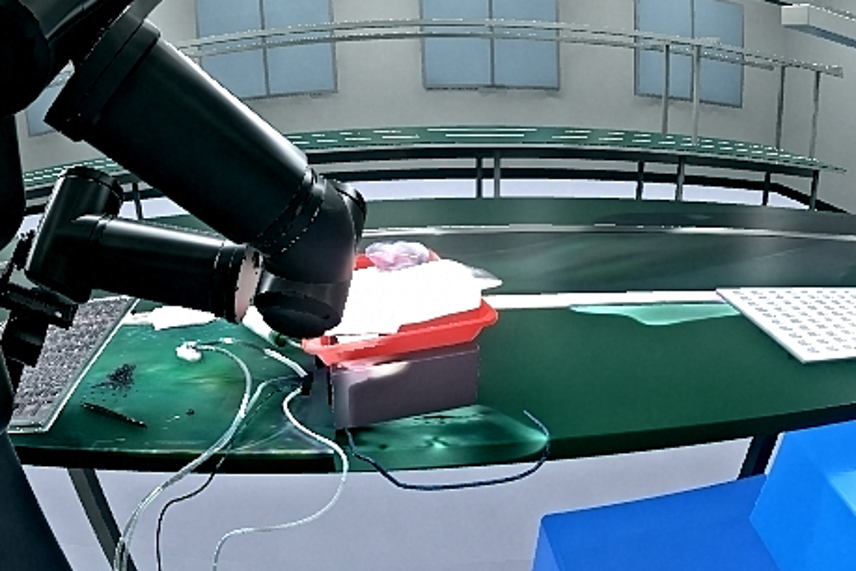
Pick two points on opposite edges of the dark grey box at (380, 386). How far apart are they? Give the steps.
Physical size ≈ 17.1 cm
Edges: (328, 392), (477, 377)
Size in pixels = √((477 − 328)² + (392 − 377)²) = 150 px
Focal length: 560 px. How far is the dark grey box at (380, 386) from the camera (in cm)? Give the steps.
Depth = focal length × physical size / size in pixels = 560 × 17.1 / 150 = 63.8 cm
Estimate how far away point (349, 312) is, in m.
0.664
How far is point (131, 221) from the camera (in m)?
0.494
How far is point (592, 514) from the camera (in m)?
0.855
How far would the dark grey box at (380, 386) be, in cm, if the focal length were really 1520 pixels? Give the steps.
Depth = focal length × physical size / size in pixels = 1520 × 17.1 / 150 = 173.3 cm
